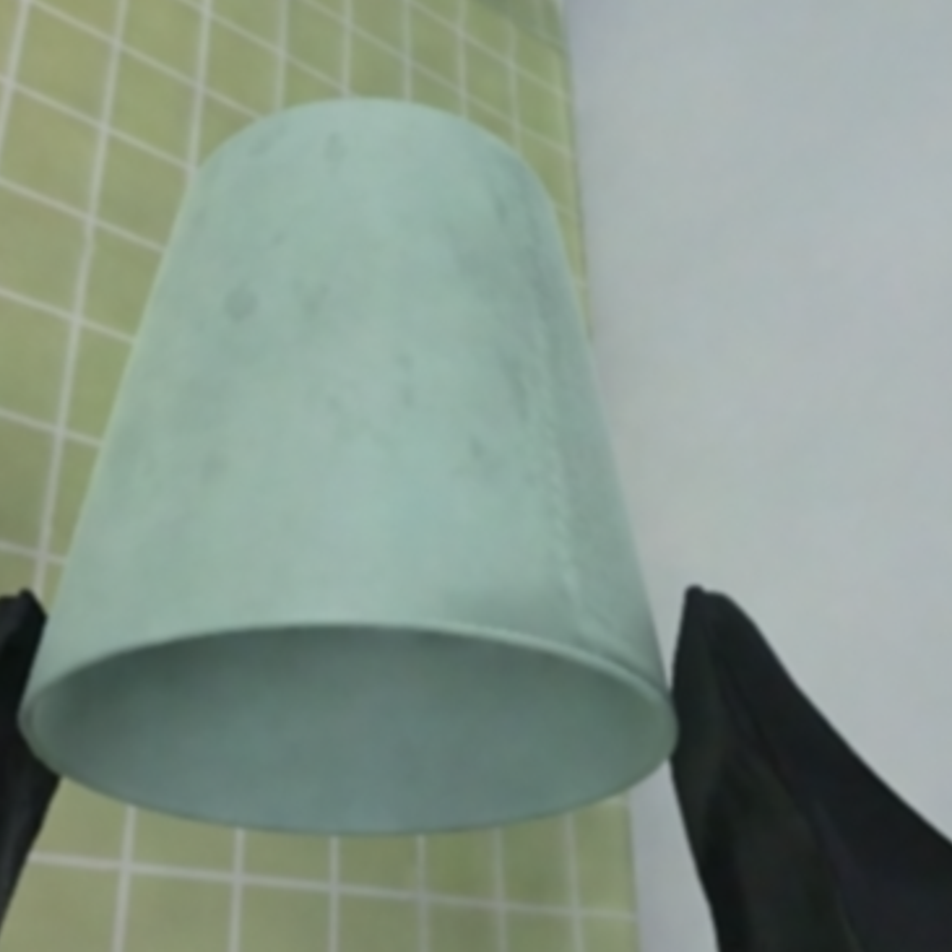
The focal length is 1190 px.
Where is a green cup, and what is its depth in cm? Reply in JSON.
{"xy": [391, 531], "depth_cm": 11.4}
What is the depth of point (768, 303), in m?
0.56
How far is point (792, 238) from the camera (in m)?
0.56
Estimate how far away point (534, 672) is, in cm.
17.1
